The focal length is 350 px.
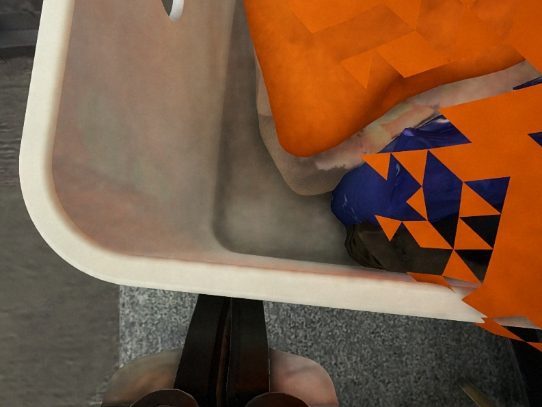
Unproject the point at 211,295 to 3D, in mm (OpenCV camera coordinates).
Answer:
(-14, 21, 76)

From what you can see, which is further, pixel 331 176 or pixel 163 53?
pixel 331 176

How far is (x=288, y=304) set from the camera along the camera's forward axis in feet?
2.794

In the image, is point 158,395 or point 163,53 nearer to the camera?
point 158,395

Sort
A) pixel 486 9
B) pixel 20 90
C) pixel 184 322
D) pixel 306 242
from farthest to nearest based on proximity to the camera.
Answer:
1. pixel 20 90
2. pixel 184 322
3. pixel 306 242
4. pixel 486 9

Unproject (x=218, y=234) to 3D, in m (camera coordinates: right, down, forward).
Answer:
(-0.033, 0.019, 0.212)

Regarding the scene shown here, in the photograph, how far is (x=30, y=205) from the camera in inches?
2.80

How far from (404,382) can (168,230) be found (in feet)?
2.939

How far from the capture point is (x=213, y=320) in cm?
6.8

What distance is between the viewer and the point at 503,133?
0.164 feet

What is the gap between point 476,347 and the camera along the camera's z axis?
86.1cm

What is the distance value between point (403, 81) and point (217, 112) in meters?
0.106

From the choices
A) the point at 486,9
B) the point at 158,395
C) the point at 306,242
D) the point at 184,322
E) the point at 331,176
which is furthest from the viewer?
the point at 184,322

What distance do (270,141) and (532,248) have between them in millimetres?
156

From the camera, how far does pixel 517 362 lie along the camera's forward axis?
0.791 meters

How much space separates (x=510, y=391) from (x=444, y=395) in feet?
0.527

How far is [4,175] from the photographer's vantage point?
0.876 m

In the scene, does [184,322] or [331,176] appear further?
[184,322]

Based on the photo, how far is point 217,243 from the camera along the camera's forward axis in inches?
7.82

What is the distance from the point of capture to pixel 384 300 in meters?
0.067

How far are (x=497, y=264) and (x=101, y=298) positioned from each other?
93.1cm

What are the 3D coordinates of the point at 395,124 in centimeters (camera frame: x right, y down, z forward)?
(5.8, -3.7, 17.0)

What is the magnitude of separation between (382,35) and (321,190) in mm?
99
